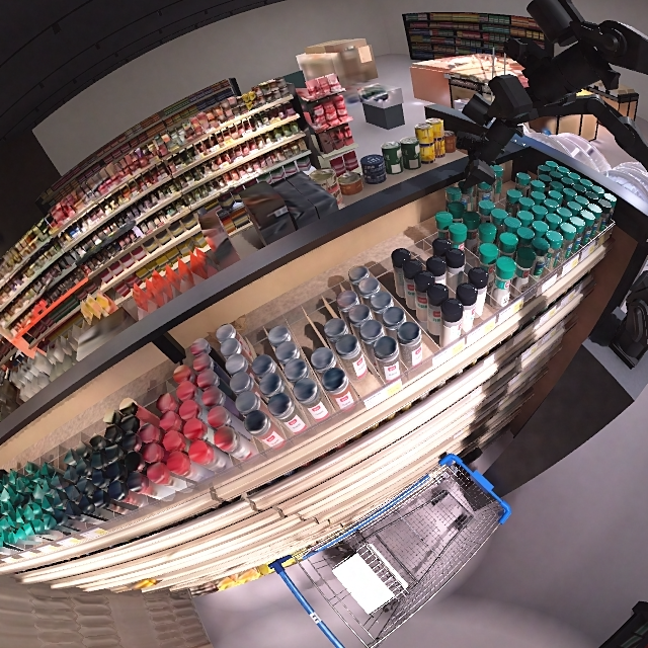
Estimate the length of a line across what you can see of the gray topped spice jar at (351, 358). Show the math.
Actual span ≈ 4.3 cm
Edges: (340, 362), (363, 354)
Span in the image = sqrt((363 - 340)^2 + (362 - 354)^2) = 24 px
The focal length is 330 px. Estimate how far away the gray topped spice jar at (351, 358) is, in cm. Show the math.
Depth = focal length * actual span / span in the image = 330 * 4.3 / 24 = 59.1 cm
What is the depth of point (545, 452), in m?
0.684
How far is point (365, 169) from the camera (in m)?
1.054
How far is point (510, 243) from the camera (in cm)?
58.6
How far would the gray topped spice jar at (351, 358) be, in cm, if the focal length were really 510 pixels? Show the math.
Depth = focal length * actual span / span in the image = 510 * 4.3 / 24 = 91.4 cm
